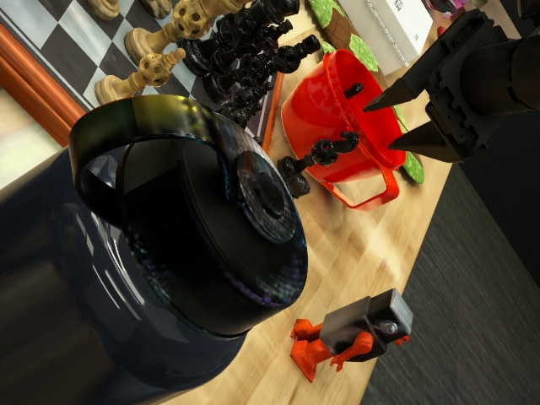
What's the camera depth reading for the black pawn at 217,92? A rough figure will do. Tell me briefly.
I'd estimate 0.70 meters.
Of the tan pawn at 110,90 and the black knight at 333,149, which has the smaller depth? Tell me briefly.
It looks like the tan pawn is nearer.
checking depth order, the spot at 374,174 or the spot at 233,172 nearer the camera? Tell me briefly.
Pretty sure it's the spot at 233,172.
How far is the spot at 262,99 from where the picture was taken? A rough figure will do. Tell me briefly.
It's about 0.79 meters away.
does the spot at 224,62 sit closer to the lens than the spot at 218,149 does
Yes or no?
No
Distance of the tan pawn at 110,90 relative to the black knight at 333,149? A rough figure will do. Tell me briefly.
About 0.28 meters, straight-line.
